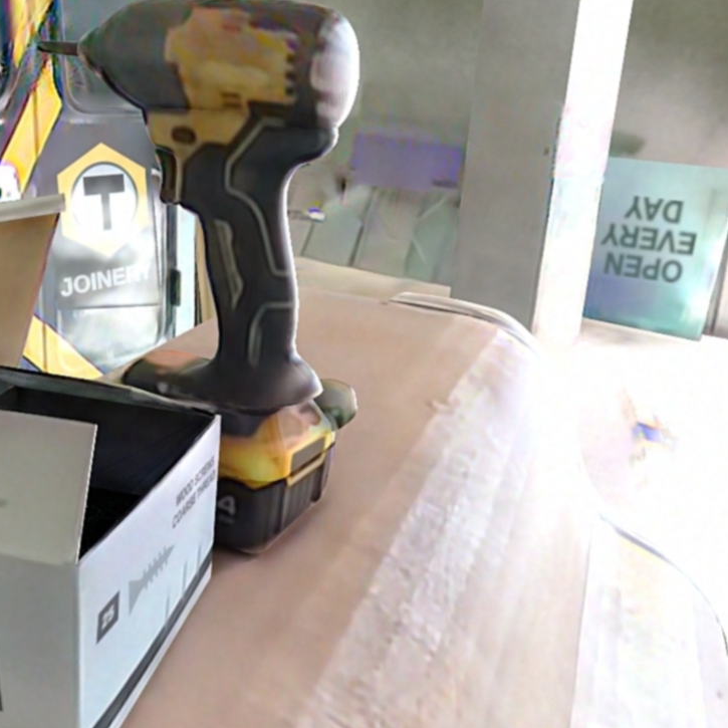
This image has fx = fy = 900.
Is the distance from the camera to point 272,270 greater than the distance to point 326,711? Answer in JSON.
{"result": true}

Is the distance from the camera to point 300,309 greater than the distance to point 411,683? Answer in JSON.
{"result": true}

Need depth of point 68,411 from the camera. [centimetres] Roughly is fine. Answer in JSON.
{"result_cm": 38}

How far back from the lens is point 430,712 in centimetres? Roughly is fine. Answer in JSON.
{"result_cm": 38}

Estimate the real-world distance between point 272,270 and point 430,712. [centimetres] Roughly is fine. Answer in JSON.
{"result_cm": 20}

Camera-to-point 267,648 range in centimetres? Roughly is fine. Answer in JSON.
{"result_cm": 36}

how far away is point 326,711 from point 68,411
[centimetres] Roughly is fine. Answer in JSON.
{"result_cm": 16}

